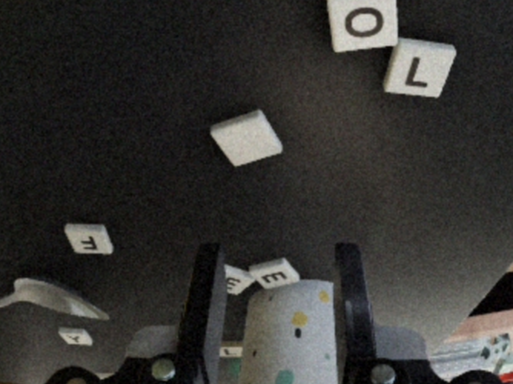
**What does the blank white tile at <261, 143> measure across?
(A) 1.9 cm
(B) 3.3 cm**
(A)

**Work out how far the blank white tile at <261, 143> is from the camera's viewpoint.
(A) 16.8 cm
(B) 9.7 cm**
(A)

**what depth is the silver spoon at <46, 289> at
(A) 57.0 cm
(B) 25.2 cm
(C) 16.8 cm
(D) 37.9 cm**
(B)

